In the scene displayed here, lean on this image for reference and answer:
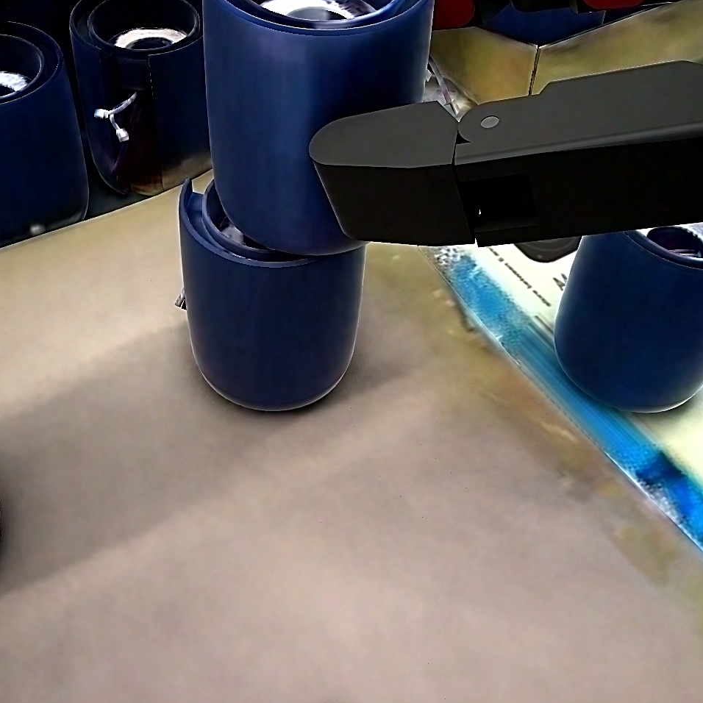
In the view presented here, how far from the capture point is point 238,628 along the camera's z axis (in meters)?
0.427

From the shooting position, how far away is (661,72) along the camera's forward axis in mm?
301

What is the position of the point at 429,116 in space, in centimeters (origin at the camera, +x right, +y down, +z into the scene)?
(2.7, -8.1, 32.5)

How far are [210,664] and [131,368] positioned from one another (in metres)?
0.172

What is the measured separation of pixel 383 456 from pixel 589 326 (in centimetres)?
12.6

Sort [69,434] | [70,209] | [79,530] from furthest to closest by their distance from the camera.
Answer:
[70,209] → [69,434] → [79,530]

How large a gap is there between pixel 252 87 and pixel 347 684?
0.253 meters

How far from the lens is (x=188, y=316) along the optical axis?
48.0cm

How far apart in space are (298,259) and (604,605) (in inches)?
8.40

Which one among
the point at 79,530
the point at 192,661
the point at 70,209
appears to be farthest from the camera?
the point at 70,209

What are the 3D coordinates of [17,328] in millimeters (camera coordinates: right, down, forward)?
(-187, -13, 528)

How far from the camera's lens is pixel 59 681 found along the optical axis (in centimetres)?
40.7

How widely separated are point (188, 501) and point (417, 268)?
206 millimetres

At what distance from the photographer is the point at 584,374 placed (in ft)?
1.699

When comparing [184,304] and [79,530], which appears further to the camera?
[184,304]

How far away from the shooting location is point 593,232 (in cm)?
32.1

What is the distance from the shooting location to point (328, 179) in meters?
0.332

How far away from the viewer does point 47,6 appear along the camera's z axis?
0.588 metres

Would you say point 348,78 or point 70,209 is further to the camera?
point 70,209

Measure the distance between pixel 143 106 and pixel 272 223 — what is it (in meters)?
0.234

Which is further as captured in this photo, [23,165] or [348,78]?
[23,165]

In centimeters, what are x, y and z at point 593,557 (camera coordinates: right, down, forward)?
(11.6, 9.9, 46.2)

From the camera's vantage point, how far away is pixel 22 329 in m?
0.528
